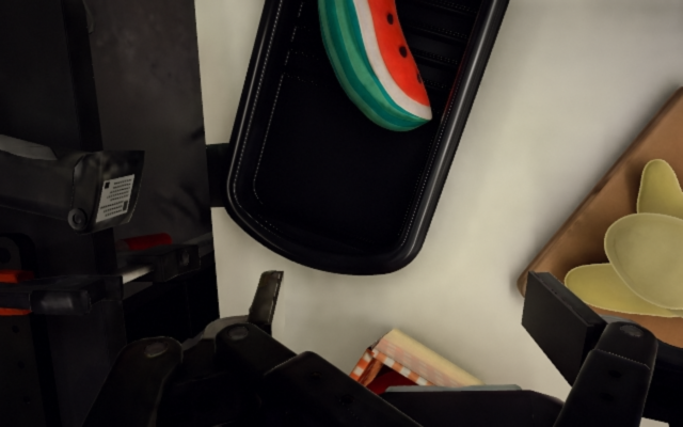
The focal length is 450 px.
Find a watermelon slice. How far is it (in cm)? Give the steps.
Position in the image: (368, 78)
Opposite edges: (336, 75), (409, 49)
Size in pixels = √((409 - 336)² + (75 - 49)²) = 77 px
True size ≈ 5.1 cm
Distance from the camera = focal length × true size / size in pixels = 450 × 5.1 / 77 = 29.8 cm
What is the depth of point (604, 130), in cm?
30.6
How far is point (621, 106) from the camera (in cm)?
30.2
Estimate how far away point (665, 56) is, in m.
0.293
